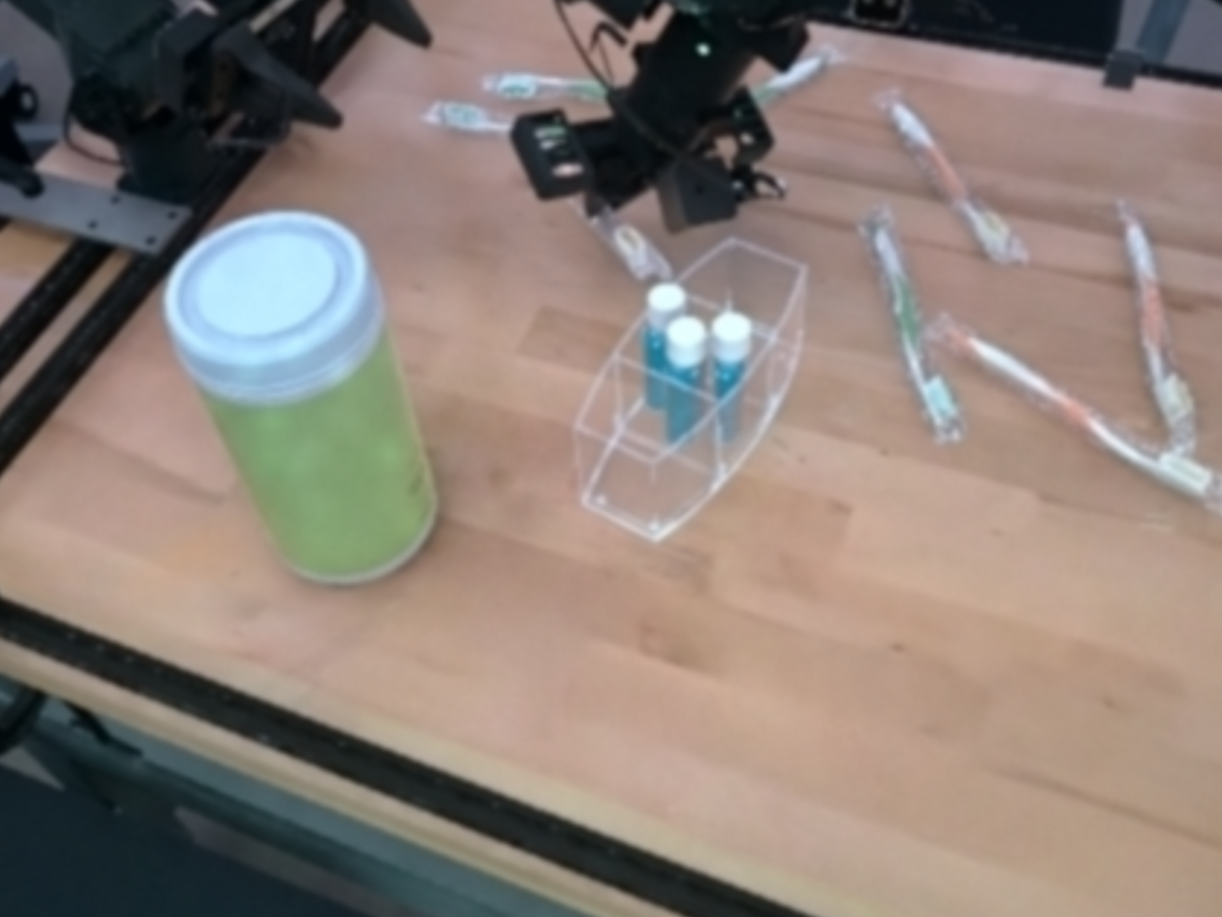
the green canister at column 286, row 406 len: 22.1 cm.
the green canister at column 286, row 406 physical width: 10.4 cm.
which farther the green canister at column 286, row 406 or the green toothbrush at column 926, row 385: The green toothbrush.
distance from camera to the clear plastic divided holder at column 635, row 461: 70.2 cm.
